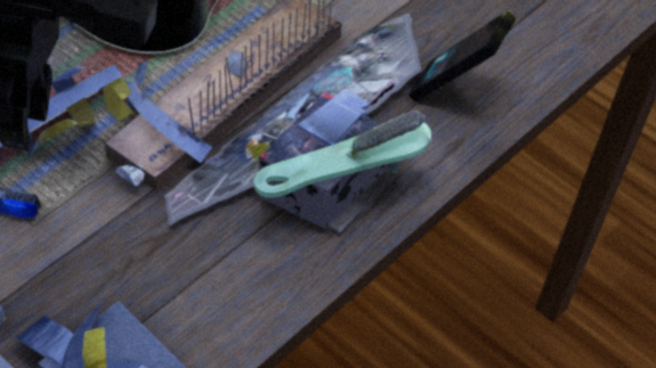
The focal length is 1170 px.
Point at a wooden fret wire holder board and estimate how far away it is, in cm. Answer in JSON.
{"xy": [294, 30], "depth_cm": 130.0}
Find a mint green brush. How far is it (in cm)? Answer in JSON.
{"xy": [398, 139], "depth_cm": 114.7}
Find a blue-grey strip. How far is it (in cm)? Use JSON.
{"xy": [168, 124], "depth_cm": 120.4}
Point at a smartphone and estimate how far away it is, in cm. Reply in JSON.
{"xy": [480, 48], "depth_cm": 116.3}
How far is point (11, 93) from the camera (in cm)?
107.1
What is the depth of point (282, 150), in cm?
114.0
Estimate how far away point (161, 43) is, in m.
1.279
